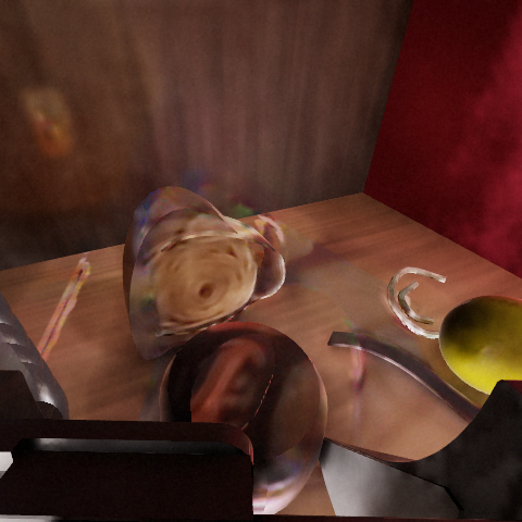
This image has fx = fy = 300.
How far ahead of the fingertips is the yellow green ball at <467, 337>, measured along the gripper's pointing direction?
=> around 4.5 centimetres
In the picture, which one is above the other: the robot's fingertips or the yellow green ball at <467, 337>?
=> the yellow green ball at <467, 337>
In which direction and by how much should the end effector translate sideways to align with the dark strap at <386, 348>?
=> 10.8 centimetres right
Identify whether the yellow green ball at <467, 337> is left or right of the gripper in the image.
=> right
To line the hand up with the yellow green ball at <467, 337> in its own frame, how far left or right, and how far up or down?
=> 13.4 centimetres right, 3.1 centimetres up
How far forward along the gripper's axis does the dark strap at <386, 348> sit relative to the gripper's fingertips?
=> around 8.0 centimetres
